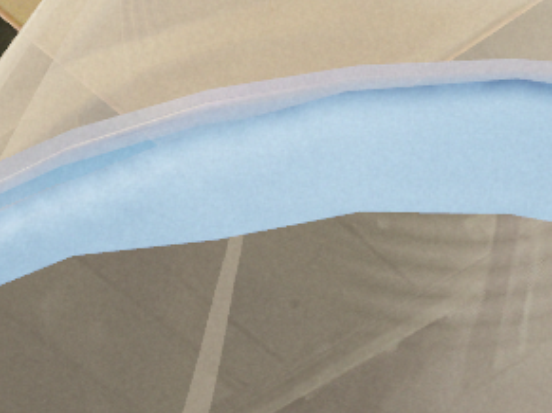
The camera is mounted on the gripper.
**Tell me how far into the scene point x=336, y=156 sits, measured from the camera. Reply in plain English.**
That's 1.6 inches.

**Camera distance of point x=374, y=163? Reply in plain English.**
I'd say 1.6 inches.

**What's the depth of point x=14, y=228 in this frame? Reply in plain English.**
Point x=14, y=228 sits about 1.7 inches away.

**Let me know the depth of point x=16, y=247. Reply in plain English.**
The depth is 1.7 inches.

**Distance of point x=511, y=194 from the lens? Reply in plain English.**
1.6 inches, roughly.

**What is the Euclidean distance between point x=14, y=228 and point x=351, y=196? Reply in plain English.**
~0.4 inches

